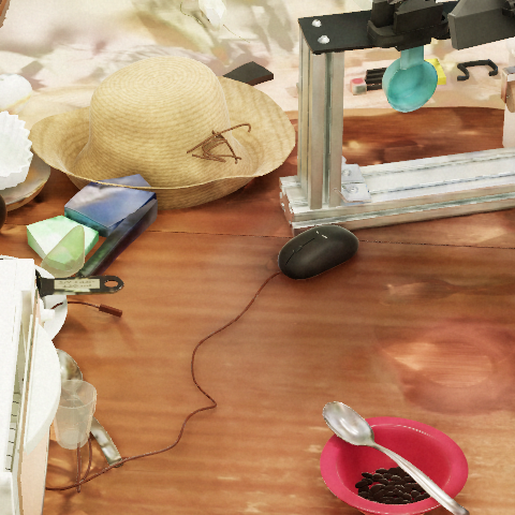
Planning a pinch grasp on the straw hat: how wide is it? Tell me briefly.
Roughly 0.7 ft.
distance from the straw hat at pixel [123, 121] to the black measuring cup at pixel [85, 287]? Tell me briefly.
1.0 ft
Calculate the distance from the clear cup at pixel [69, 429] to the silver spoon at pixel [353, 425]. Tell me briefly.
Just about 1.0 ft.
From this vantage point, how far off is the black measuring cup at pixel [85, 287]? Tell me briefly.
7.7 ft or so.
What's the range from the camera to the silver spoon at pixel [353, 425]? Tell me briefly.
Depth: 7.1 ft.
